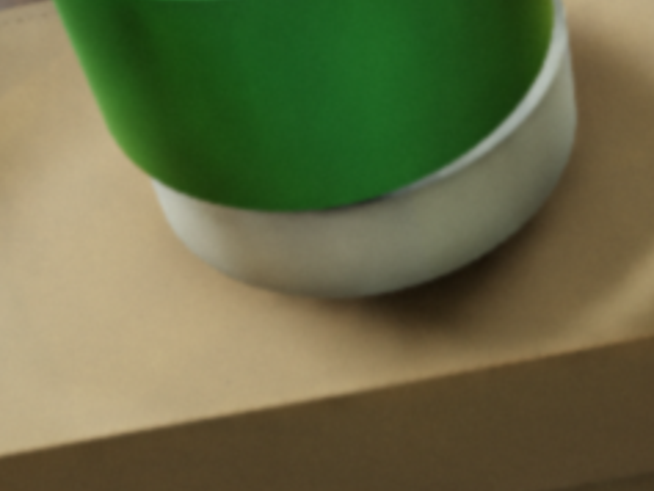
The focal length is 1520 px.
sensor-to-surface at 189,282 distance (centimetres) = 30.5
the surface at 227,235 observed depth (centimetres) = 29.0
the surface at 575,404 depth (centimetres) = 28.6
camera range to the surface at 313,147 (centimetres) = 25.4
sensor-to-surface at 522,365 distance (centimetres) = 27.8
